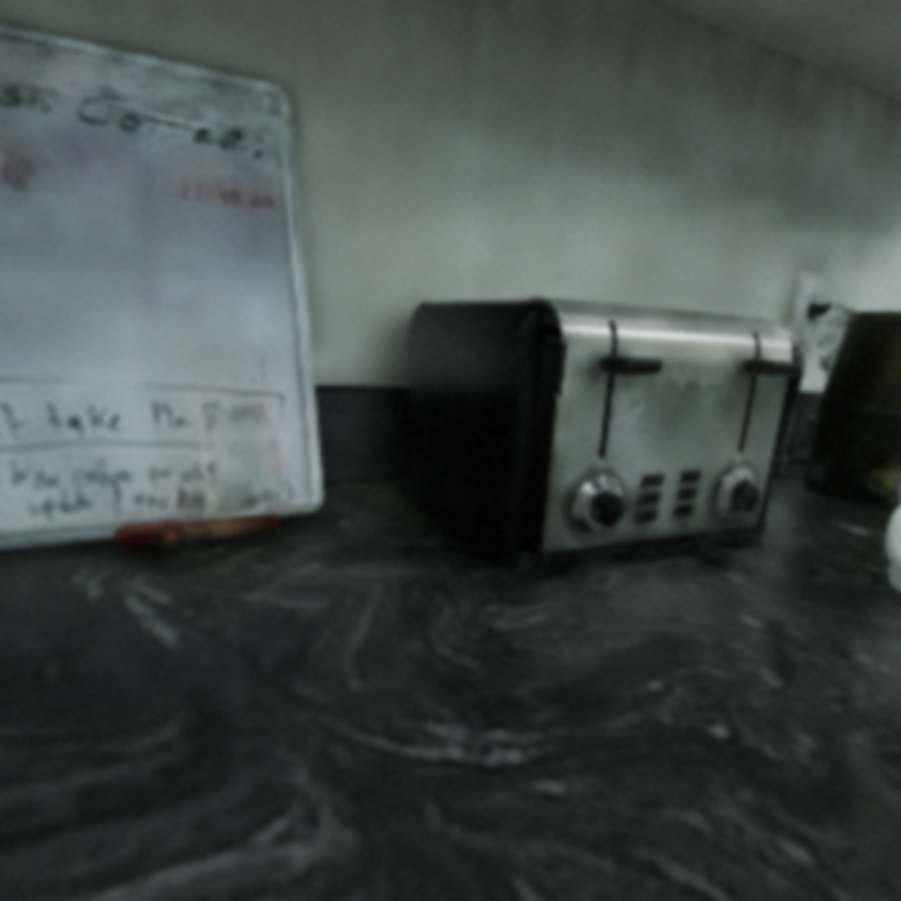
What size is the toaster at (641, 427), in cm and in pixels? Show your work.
True span ~ 32.1 cm
Edge pixels: (413, 434), (789, 424)
Span in pixels = sqrt((789 - 413)**2 + (434 - 424)**2) = 376 px
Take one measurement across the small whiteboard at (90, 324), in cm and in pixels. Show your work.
True span ~ 35.6 cm
Edge pixels: (65, 38), (110, 537)
Span in pixels = sqrt((110 - 65)**2 + (537 - 38)**2) = 501 px
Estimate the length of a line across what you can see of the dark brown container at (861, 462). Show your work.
True span ~ 19.0 cm
Edge pixels: (856, 499), (895, 326)
Span in pixels = sqrt((895 - 856)**2 + (499 - 326)**2) = 177 px
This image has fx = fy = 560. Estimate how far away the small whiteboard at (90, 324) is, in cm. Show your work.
Depth = focal length * true span / span in pixels = 560 * 35.6 / 501 = 39.8 cm
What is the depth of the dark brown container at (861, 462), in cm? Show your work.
Depth = focal length * true span / span in pixels = 560 * 19.0 / 177 = 60.1 cm
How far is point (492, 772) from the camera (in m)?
0.22
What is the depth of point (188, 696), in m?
0.25
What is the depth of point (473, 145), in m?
0.55
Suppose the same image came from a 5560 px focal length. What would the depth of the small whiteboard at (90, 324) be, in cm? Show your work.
Depth = focal length * true span / span in pixels = 5560 * 35.6 / 501 = 395.1 cm
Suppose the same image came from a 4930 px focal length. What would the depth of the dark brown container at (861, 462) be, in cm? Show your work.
Depth = focal length * true span / span in pixels = 4930 * 19.0 / 177 = 529.2 cm
